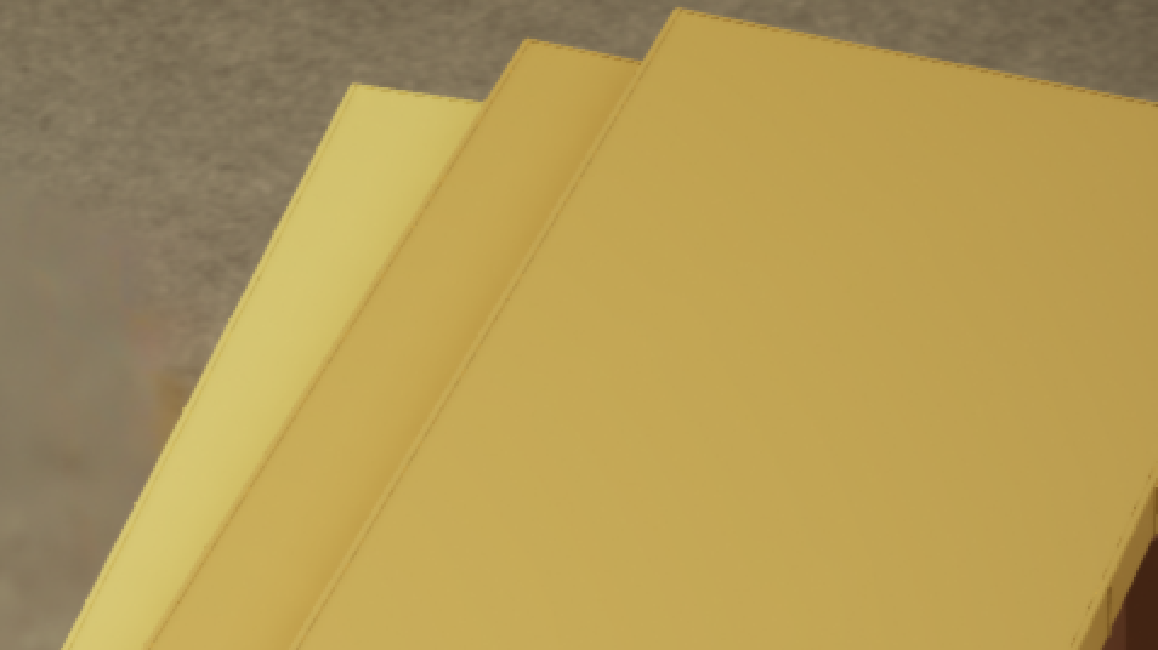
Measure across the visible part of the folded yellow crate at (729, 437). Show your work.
Real size: about 39.8 cm
Edge pixels: (463, 360), (1150, 542)
Apparent size = sqrt((1150 - 463)^2 + (542 - 360)^2) = 711 px
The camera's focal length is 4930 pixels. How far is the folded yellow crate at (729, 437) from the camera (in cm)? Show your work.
Depth = focal length * real size / apparent size = 4930 * 39.8 / 711 = 276.0 cm
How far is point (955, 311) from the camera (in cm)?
273.5
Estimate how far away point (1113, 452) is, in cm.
264.5
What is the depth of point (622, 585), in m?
2.616
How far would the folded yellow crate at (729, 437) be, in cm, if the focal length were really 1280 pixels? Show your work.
Depth = focal length * real size / apparent size = 1280 * 39.8 / 711 = 71.7 cm
